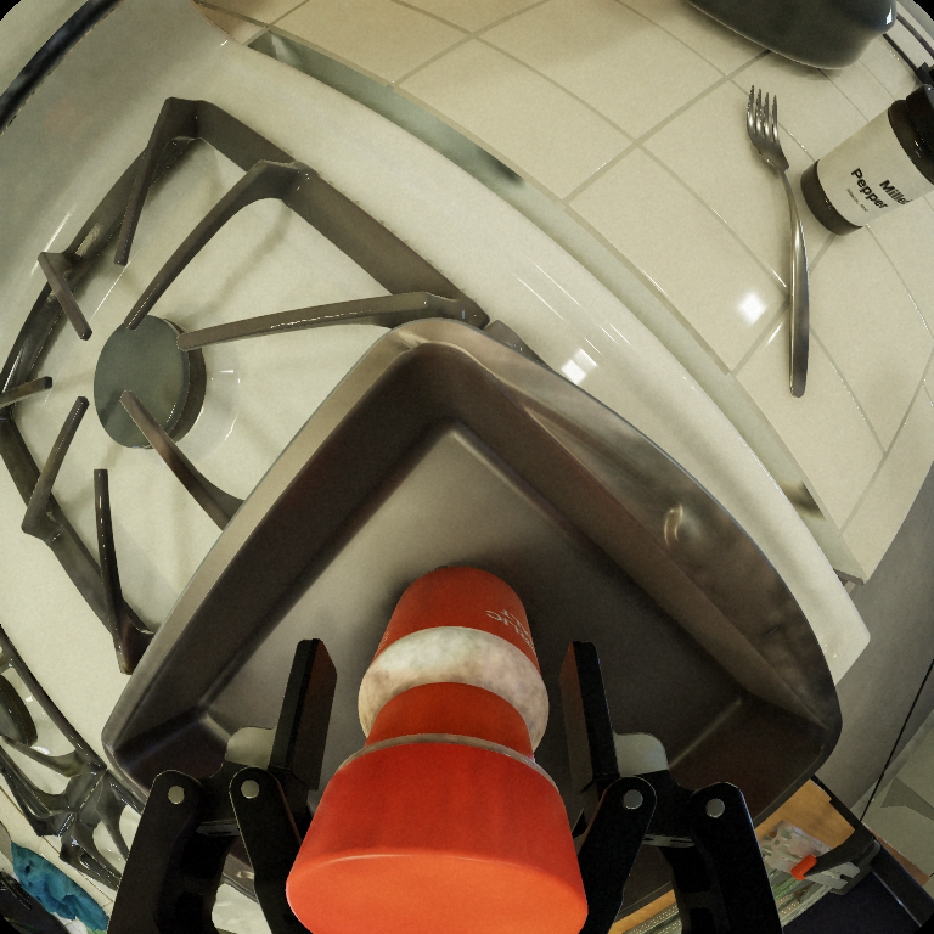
Quick sanity check: is the spice jar @ (850, 195) closer than 50 centimetres to the end effector tips?
=> yes
Quick sanity check: is the burner grate @ (353, 236) closer than 29 centimetres to the end effector tips?
=> yes
Quick sanity check: is the utensil closer than 40 centimetres to the end effector tips?
=> yes
Quick sanity check: is point (264, 281) closer than 8.5 centimetres to the end effector tips?
=> no
